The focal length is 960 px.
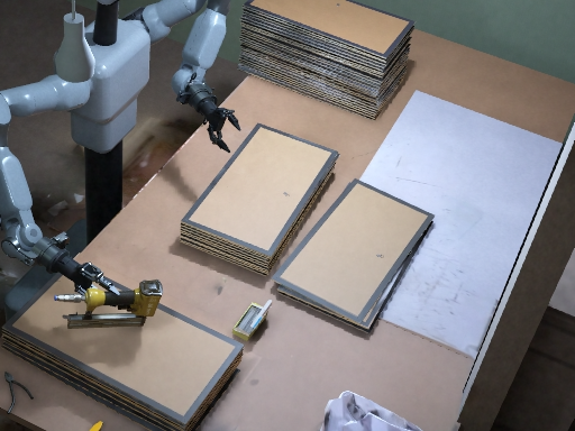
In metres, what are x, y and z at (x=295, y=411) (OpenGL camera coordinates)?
(0.023, -0.530, -2.594)

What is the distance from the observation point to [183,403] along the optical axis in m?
2.461

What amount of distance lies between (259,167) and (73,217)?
1.486 metres

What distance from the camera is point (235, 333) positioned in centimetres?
275.9

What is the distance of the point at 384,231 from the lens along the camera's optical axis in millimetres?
3107

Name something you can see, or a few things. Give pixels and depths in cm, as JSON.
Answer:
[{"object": "yellow black nail gun", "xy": [148, 301], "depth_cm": 251.8}]

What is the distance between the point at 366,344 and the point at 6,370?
39.84 inches

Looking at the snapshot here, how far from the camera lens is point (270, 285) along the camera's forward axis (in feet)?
9.586

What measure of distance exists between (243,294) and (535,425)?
91.6 cm

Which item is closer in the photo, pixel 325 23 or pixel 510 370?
pixel 510 370

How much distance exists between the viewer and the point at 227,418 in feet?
8.369

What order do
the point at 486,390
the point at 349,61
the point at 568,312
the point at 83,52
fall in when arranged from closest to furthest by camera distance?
1. the point at 83,52
2. the point at 568,312
3. the point at 486,390
4. the point at 349,61

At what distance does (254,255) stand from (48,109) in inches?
29.12

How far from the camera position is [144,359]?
254.8 centimetres

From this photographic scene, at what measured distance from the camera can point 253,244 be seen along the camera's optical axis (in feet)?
9.494

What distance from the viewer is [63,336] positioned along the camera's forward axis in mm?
2572

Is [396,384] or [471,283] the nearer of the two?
[396,384]

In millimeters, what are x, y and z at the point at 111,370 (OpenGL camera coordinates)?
(-460, -407, -2509)
